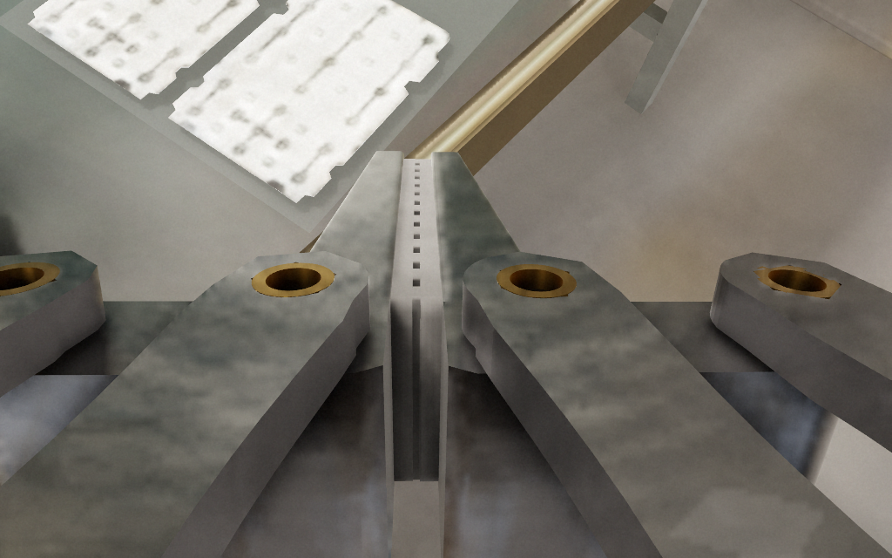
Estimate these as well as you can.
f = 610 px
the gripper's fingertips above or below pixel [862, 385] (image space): above
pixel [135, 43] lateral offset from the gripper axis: left by 0.079 m
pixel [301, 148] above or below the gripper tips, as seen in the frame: above
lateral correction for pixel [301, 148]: left
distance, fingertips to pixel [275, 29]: 0.102 m
